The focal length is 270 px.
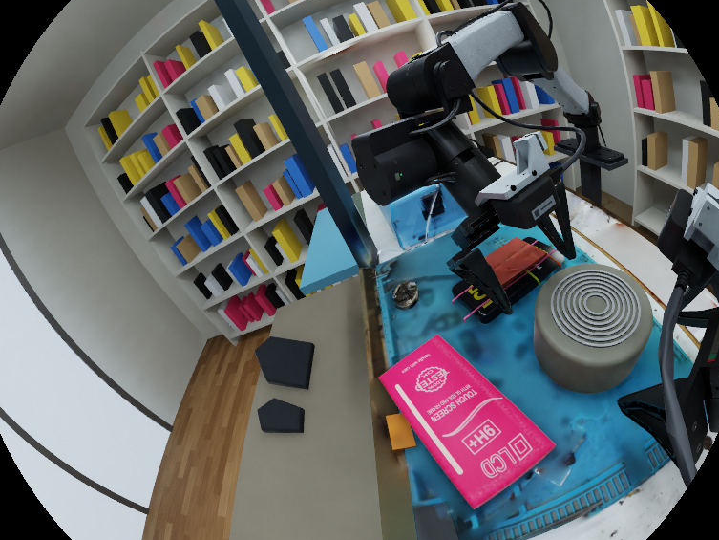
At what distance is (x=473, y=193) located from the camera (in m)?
0.24

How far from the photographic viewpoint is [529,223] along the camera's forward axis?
163 millimetres

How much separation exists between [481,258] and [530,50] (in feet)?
1.13

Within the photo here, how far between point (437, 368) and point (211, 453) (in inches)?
65.24

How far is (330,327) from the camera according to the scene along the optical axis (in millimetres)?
1049

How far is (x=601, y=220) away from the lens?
1.228ft

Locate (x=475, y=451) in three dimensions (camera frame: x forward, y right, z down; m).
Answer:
(0.172, 0.094, 0.147)

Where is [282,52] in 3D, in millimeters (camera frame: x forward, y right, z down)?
(1054, -401, -1129)

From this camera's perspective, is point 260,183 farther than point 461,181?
Yes

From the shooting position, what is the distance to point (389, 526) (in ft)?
0.52

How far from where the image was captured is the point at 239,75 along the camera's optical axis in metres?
1.04

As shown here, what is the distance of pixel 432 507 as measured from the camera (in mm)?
161

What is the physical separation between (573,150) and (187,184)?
187.4 cm

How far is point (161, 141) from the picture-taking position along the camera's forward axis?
1161 millimetres

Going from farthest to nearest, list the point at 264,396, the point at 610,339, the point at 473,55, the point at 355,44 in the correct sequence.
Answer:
the point at 355,44 > the point at 264,396 > the point at 473,55 > the point at 610,339

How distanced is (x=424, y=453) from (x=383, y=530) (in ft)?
0.27

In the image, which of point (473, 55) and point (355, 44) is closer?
point (473, 55)
